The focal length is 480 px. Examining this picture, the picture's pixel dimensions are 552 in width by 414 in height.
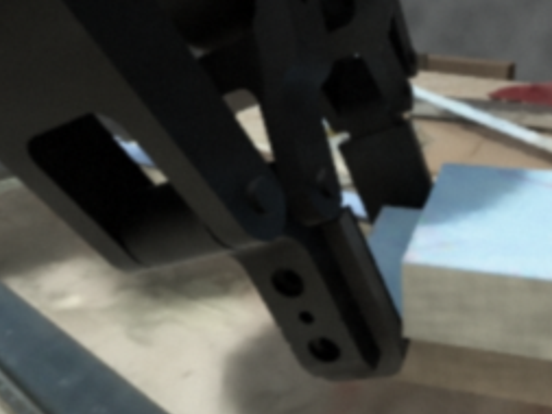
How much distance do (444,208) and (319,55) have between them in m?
0.045

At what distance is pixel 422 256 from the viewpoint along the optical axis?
0.087m

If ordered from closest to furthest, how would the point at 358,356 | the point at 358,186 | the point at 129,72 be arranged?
the point at 129,72, the point at 358,356, the point at 358,186

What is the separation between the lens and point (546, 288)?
76 millimetres

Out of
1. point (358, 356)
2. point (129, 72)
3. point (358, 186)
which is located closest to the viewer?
point (129, 72)

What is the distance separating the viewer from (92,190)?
0.072 meters

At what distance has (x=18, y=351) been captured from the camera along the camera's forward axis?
0.304 metres

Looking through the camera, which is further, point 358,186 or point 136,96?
point 358,186

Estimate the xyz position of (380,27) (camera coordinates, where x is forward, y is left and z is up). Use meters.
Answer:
(0.118, -0.027, 0.044)

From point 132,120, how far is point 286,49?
30 mm

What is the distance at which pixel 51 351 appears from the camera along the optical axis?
0.977 ft

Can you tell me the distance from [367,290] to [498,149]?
0.539m

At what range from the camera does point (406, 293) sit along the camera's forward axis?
3.53 inches

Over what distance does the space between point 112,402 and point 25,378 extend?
5.7 cm

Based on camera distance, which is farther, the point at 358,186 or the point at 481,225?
the point at 358,186

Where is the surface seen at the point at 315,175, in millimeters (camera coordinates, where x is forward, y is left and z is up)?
(81, -7, 5)

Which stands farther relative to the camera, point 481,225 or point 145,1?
point 481,225

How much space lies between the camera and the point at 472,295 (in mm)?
83

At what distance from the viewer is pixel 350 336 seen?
3.48 inches

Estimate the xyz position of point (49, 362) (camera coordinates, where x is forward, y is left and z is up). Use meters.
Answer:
(0.290, 0.114, -0.084)

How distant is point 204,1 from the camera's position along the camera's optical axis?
85 mm

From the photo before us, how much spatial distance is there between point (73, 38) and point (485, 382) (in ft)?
0.310
